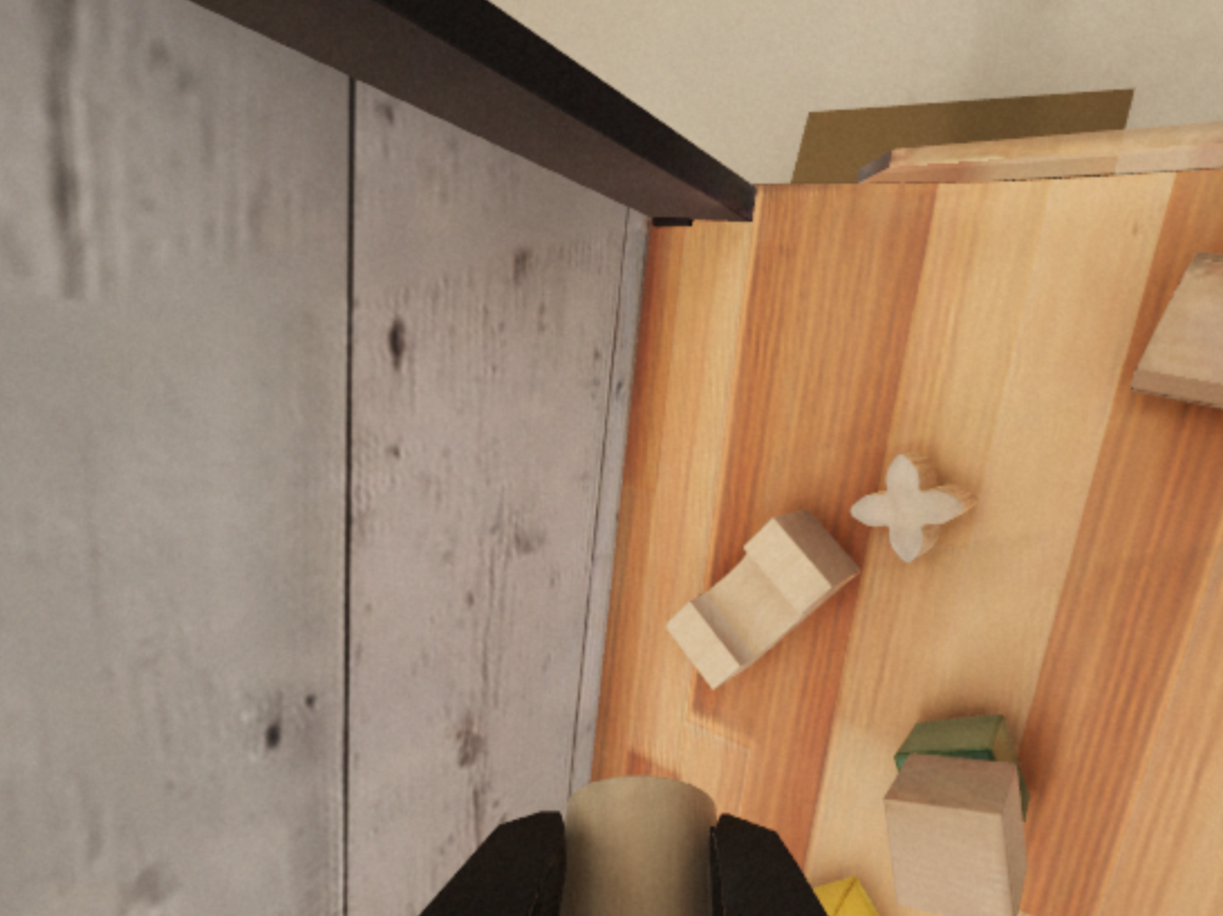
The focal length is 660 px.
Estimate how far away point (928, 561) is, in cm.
21.6
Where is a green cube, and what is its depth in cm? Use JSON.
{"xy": [955, 742], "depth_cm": 19.7}
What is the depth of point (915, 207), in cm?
20.5
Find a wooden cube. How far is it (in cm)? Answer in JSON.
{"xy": [948, 829], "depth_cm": 16.5}
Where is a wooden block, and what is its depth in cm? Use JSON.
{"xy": [729, 617], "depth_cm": 23.5}
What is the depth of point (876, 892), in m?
0.242
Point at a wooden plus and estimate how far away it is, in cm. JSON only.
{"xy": [912, 502], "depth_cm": 19.3}
